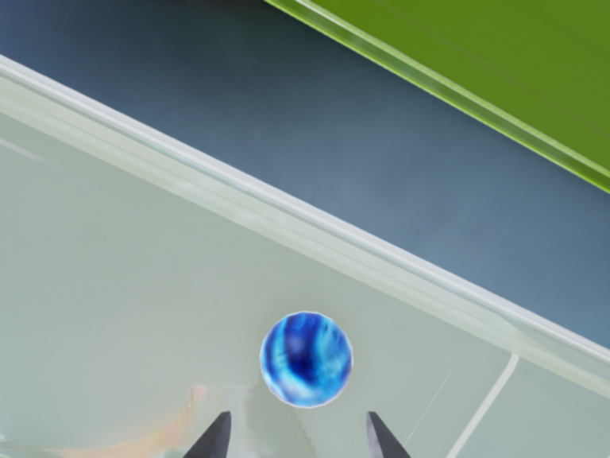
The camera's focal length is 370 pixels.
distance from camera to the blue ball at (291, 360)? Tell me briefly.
Approximately 4.0 inches.
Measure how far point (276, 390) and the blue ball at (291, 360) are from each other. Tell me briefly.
Just about 0.5 inches.
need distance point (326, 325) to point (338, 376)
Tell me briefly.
About 0.6 inches apart.
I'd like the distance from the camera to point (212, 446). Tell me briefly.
Approximately 3.0 inches.
